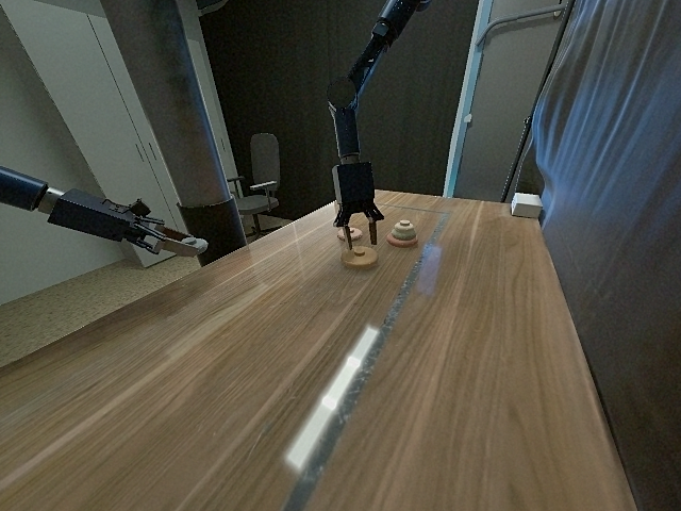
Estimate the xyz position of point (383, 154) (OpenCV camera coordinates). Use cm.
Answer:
(41.1, -95.9, 218.6)

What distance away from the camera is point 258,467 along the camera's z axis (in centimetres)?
23.1

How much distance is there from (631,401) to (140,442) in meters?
0.521

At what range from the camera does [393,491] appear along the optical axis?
21.3 centimetres

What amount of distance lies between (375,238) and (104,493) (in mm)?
525

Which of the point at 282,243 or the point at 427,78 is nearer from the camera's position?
the point at 282,243

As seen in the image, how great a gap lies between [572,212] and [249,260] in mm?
745

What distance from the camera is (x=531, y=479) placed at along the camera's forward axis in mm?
216

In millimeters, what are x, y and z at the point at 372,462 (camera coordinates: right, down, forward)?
(33, 209, 232)

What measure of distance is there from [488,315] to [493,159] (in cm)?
191.9

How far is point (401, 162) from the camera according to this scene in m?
2.113

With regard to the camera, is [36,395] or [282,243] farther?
[282,243]

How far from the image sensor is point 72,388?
1.026ft

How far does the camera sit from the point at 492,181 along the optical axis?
1.886 m

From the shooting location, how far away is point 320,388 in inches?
11.79

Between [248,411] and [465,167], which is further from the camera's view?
[465,167]

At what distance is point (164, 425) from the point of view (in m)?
0.268
